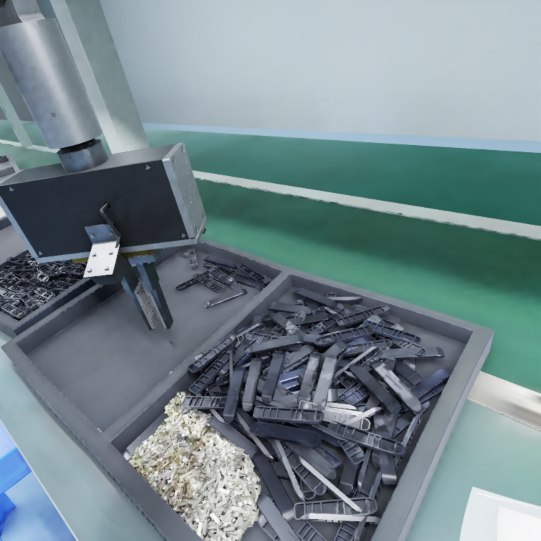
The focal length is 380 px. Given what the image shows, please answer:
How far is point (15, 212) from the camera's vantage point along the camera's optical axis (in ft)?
1.082

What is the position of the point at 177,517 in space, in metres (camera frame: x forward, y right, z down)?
(0.279, -0.068, 0.180)

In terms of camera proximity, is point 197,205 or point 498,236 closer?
point 197,205

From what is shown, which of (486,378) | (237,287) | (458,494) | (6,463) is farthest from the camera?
(6,463)

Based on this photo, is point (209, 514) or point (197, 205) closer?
point (209, 514)

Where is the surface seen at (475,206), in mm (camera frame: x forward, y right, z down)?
(624, 336, -104)

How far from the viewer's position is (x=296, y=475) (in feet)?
1.000

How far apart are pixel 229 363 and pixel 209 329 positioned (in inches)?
4.15

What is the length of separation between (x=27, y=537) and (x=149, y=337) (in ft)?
3.403

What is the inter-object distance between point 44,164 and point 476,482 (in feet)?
5.140

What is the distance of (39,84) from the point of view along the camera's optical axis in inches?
10.55

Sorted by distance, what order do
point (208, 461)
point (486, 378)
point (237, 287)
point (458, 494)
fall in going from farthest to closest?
point (237, 287) → point (486, 378) → point (208, 461) → point (458, 494)

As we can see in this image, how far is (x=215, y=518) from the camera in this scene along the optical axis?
286mm

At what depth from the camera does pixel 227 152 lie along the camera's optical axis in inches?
43.72

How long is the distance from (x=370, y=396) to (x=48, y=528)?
1206mm

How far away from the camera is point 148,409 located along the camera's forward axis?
1.203ft

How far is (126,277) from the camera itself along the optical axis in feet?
1.247

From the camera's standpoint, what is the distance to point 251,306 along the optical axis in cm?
46.4

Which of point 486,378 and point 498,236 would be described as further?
point 498,236

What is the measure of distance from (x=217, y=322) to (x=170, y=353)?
0.225 ft

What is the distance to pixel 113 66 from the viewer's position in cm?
49.9

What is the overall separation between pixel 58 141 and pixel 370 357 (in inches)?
12.90

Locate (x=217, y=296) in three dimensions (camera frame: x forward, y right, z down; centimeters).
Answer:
(52.4, -7.3, 3.6)
